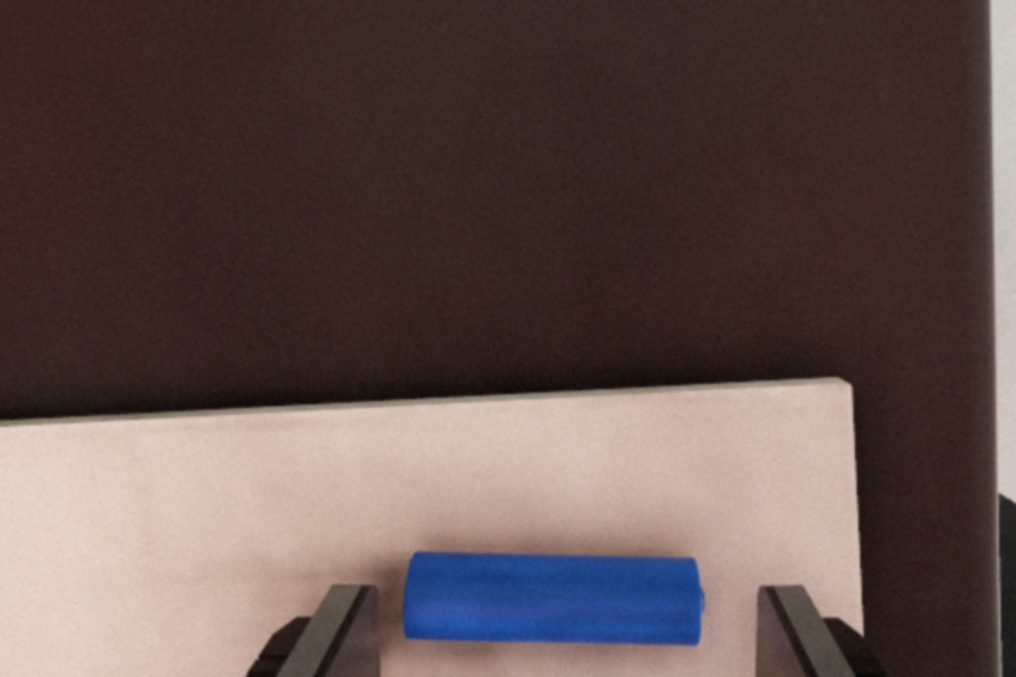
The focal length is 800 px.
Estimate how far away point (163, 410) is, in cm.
15.3
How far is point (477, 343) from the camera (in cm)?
15.5
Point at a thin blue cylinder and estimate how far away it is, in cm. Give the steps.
Location: (662, 585)
Edge pixels: (404, 595), (703, 601)
Size in pixels = √((703 − 404)² + (601 − 595)²) = 299 px
Physical size ≈ 4.9 cm
Depth = focal length × physical size ÷ size in pixels = 800 × 4.9 ÷ 299 = 13.1 cm
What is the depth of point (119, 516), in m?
0.14
